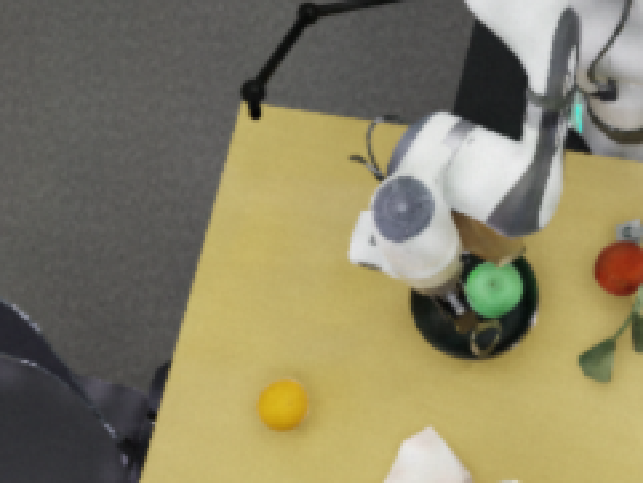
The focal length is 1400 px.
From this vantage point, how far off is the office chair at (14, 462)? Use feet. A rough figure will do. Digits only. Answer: 8
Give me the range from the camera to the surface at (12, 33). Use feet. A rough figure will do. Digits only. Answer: 11
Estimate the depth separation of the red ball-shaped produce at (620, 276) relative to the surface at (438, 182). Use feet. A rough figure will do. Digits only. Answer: 1
